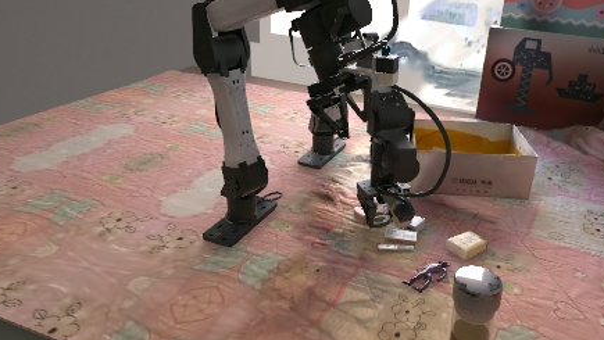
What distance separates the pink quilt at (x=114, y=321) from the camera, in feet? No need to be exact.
Roughly 3 ft from the viewpoint.

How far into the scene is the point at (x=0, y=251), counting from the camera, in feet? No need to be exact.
The depth is 3 ft.

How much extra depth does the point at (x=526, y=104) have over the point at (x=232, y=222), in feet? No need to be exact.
by 2 ft

